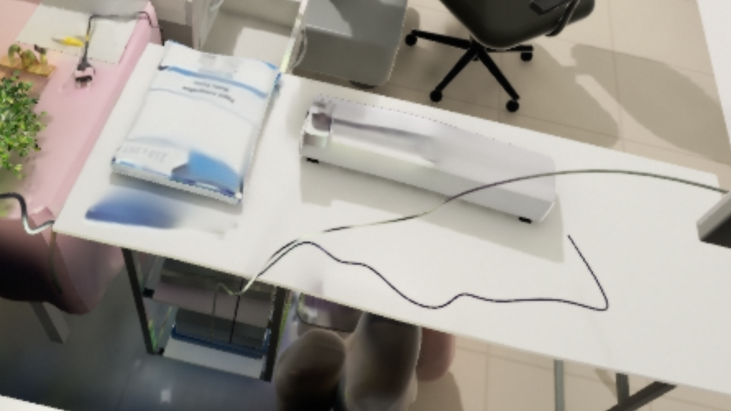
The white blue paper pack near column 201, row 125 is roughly 0.23 m across.
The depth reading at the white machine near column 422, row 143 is 1.26 m.
